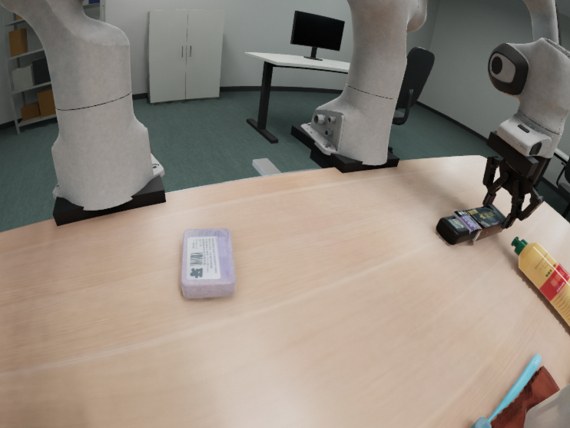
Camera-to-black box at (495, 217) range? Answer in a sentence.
I'd say 44.8cm.
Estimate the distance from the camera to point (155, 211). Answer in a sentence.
The camera is 37.8cm from point (155, 211).
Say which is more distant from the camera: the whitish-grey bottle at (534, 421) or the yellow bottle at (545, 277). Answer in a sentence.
The more distant is the yellow bottle.
